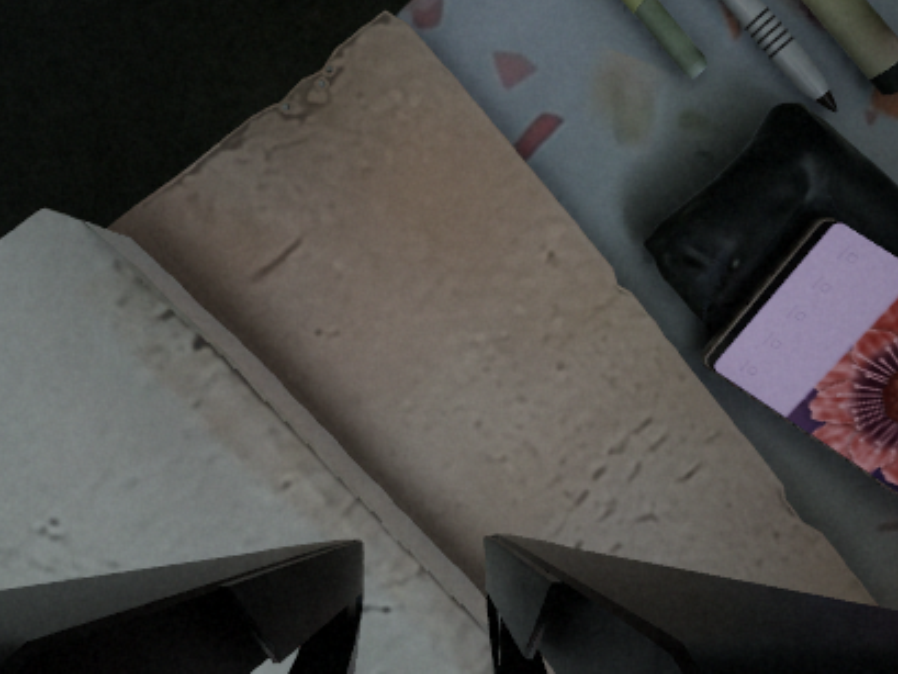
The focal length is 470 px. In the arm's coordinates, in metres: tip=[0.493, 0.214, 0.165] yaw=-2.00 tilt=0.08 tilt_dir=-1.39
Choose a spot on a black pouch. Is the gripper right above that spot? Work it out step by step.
Black pouch: at (828, 176)
Spot straight below the gripper: (427, 476)
Error right in the picture ~ 0.148 m
Error up in the picture ~ 0.109 m
Picture right, in the arm's axes = (cos(yaw), sin(yaw)) = (cos(-2.00), sin(-2.00)) = (-0.416, -0.909)
Picture up, in the arm's axes = (-sin(yaw), cos(yaw)) = (0.909, -0.416)
Move = error right * picture right + error up * picture up = 0.148 * (-0.416, -0.909) + 0.109 * (0.909, -0.416) = (0.038, -0.180) m
New position = tip + move = (0.493, 0.214) + (0.038, -0.180) = (0.531, 0.034) m
Distance to move = sqrt(0.038**2 + (-0.180)**2) = 0.184 m
Lined up (within 0.02 m)? 0.184 >= 0.02, so no
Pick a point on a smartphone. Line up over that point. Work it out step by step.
Smartphone: at (868, 376)
Spot straight below the gripper: (427, 476)
Error right in the picture ~ 0.167 m
Error up in the picture ~ 0.035 m
Picture right, in the arm's axes = (cos(yaw), sin(yaw)) = (cos(-2.00), sin(-2.00)) = (-0.416, -0.909)
Picture up, in the arm's axes = (-sin(yaw), cos(yaw)) = (0.909, -0.416)
Move = error right * picture right + error up * picture up = 0.167 * (-0.416, -0.909) + 0.035 * (0.909, -0.416) = (-0.038, -0.166) m
New position = tip + move = (0.493, 0.214) + (-0.038, -0.166) = (0.455, 0.048) m
Distance to move = sqrt((-0.038)**2 + (-0.166)**2) = 0.170 m
Already lined up (within 0.02 m)? 0.170 >= 0.02, so no
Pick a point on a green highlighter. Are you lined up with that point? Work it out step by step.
Green highlighter: at (657, 14)
Spot straight below the gripper: (427, 476)
Error right in the picture ~ 0.095 m
Error up in the picture ~ 0.184 m
Picture right, in the arm's axes = (cos(yaw), sin(yaw)) = (cos(-2.00), sin(-2.00)) = (-0.416, -0.909)
Picture up, in the arm's axes = (-sin(yaw), cos(yaw)) = (0.909, -0.416)
Move = error right * picture right + error up * picture up = 0.095 * (-0.416, -0.909) + 0.184 * (0.909, -0.416) = (0.128, -0.163) m
New position = tip + move = (0.493, 0.214) + (0.128, -0.163) = (0.621, 0.051) m
Distance to move = sqrt(0.128**2 + (-0.163)**2) = 0.207 m
Lined up (within 0.02 m)? 0.207 >= 0.02, so no
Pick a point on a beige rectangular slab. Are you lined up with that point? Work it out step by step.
Beige rectangular slab: at (383, 156)
Spot straight below the gripper: (427, 476)
Error right in the picture ~ -0.017 m
Error up in the picture ~ 0.116 m
Picture right, in the arm's axes = (cos(yaw), sin(yaw)) = (cos(-2.00), sin(-2.00)) = (-0.416, -0.909)
Picture up, in the arm's axes = (-sin(yaw), cos(yaw)) = (0.909, -0.416)
Move = error right * picture right + error up * picture up = -0.017 * (-0.416, -0.909) + 0.116 * (0.909, -0.416) = (0.113, -0.033) m
New position = tip + move = (0.493, 0.214) + (0.113, -0.033) = (0.606, 0.181) m
Distance to move = sqrt(0.113**2 + (-0.033)**2) = 0.118 m
Lined up (within 0.02 m)? 0.118 >= 0.02, so no
